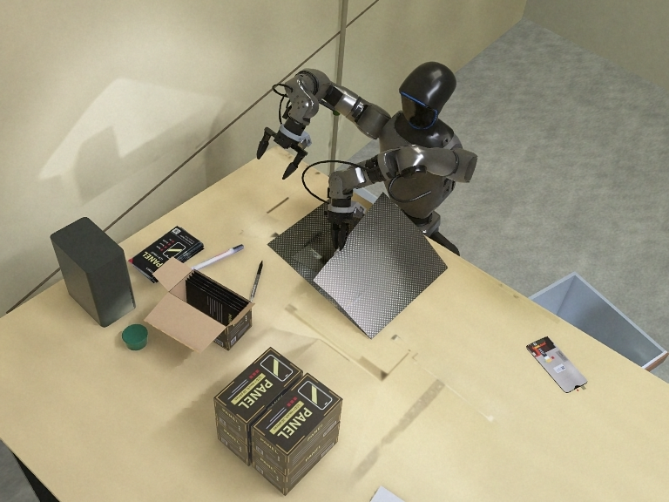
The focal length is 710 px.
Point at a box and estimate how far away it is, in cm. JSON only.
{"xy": [309, 421], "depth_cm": 138.3}
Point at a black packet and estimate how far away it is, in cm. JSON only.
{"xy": [182, 241], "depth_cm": 186.5}
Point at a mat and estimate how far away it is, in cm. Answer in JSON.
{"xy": [370, 277], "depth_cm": 179.2}
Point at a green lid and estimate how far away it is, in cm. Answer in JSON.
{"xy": [138, 338], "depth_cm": 166.0}
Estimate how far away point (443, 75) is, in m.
1.67
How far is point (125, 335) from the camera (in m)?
1.67
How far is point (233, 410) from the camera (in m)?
1.39
